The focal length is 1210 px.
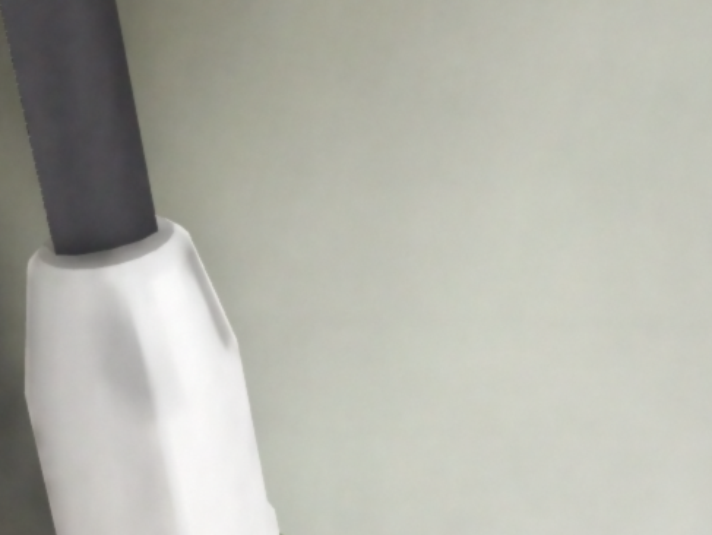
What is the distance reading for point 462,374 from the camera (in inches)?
5.72

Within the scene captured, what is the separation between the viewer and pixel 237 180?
12.9 cm

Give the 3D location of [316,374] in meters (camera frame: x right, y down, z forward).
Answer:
(-0.005, 0.013, 0.143)

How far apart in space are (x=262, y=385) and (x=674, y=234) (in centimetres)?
4.9

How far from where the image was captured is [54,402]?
0.220 feet

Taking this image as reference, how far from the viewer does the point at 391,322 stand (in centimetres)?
14.0

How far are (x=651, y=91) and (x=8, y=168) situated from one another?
2.67 inches

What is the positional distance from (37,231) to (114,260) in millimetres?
68

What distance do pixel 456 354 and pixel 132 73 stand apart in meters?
0.05

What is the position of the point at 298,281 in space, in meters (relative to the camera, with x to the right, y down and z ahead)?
(-0.007, 0.002, 0.136)

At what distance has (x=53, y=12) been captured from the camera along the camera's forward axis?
2.37 inches

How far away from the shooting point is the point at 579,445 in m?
0.15

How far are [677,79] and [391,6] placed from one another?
0.03 metres

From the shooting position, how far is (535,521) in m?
0.16

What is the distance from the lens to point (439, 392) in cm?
14.6

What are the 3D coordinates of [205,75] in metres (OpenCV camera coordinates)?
(-0.015, -0.020, 0.123)

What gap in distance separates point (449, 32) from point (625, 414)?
5.4 centimetres

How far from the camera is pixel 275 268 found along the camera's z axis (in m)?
0.14
